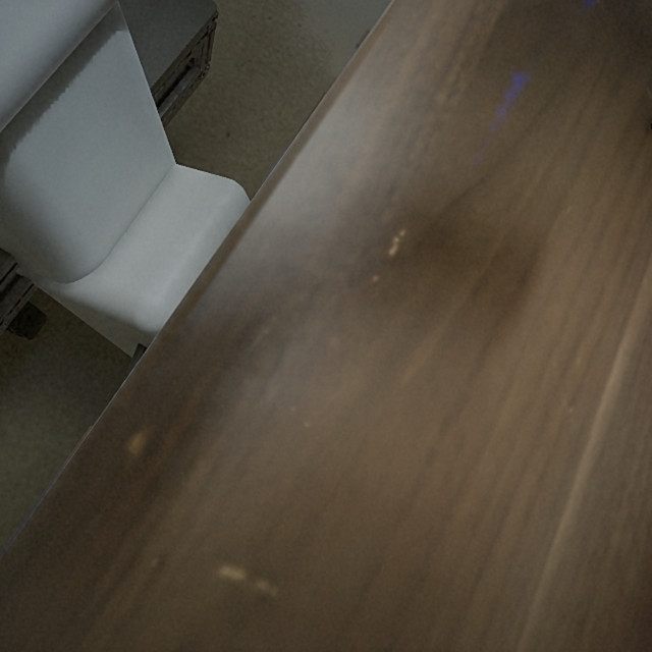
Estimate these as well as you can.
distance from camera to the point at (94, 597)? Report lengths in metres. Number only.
0.10

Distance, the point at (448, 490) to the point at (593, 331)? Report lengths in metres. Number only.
0.06

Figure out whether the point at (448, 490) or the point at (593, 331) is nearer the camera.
point at (448, 490)

